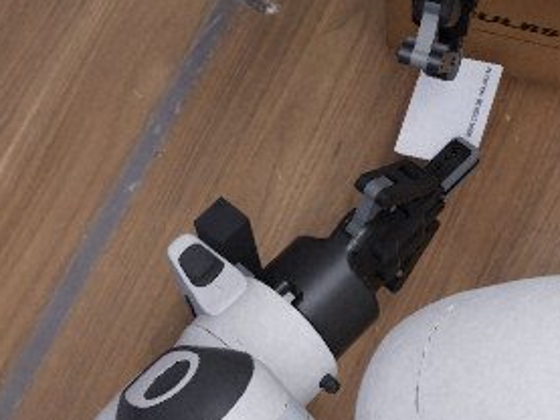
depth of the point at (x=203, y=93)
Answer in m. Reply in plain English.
Roughly 1.28 metres.

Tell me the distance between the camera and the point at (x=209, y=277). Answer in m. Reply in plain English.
Estimated at 1.01 metres.

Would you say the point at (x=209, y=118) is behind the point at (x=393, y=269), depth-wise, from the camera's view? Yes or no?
yes

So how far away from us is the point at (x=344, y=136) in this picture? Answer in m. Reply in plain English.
Depth: 1.26 metres.

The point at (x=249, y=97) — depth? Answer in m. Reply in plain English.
1.28 metres.

